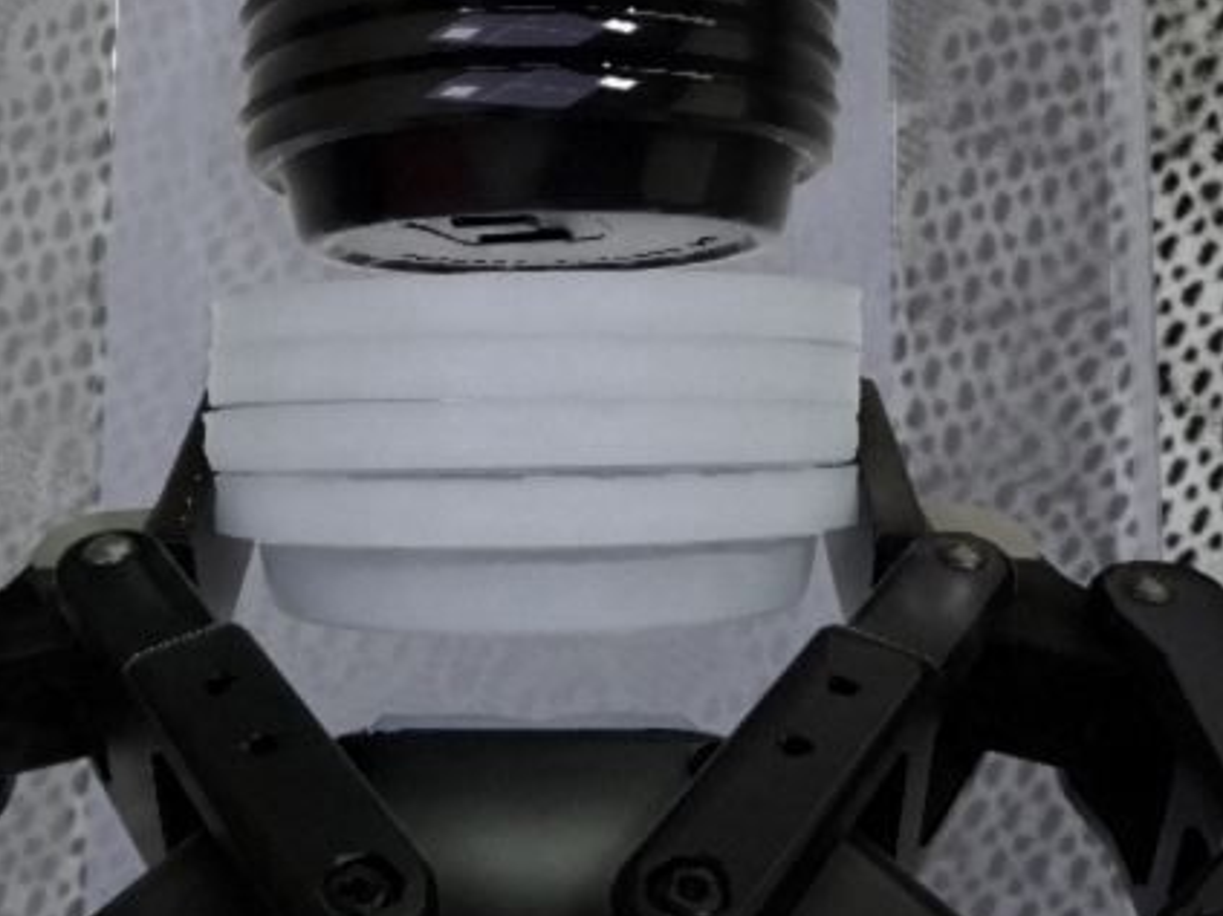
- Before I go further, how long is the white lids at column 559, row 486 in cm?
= 7.4
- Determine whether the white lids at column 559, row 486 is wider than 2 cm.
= Yes
